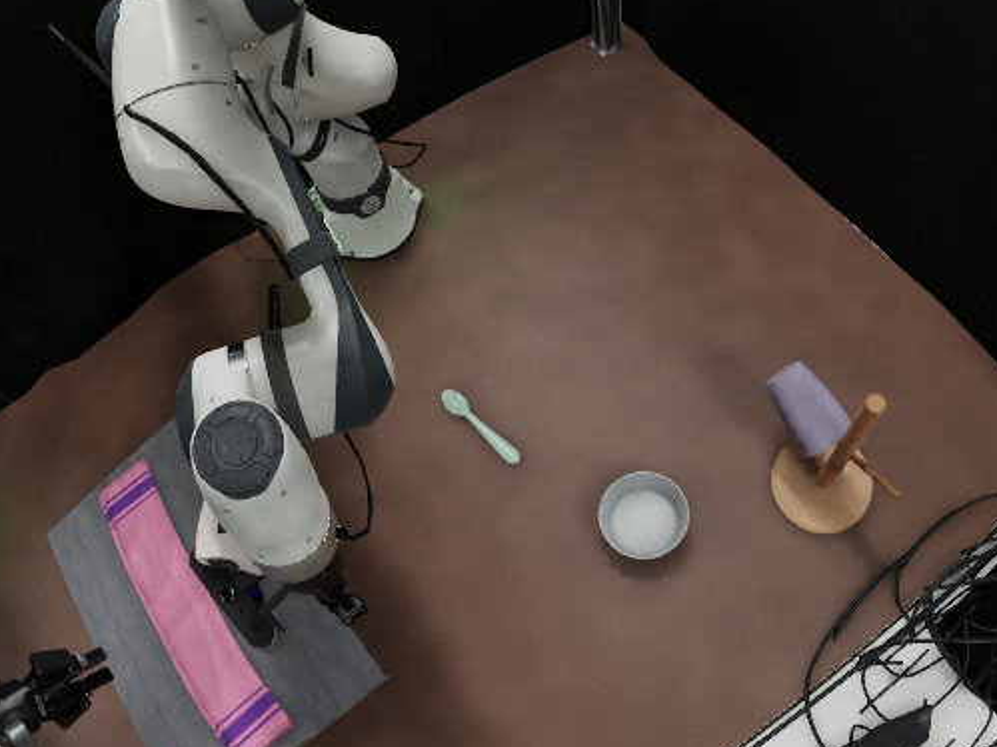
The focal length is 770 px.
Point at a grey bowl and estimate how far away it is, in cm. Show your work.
Location: (650, 502)
Opposite edges: (599, 515), (689, 515)
Size in the image = 689 - 599 = 90 px
Real size: about 11.9 cm
Distance from the camera = focal length * real size / size in the image = 770 * 11.9 / 90 = 101.8 cm
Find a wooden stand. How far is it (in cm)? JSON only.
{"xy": [818, 498], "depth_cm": 102.5}
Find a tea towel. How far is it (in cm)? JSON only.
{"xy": [238, 694], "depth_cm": 89.0}
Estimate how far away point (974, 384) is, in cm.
107.8
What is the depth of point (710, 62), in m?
1.225
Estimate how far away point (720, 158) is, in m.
1.259
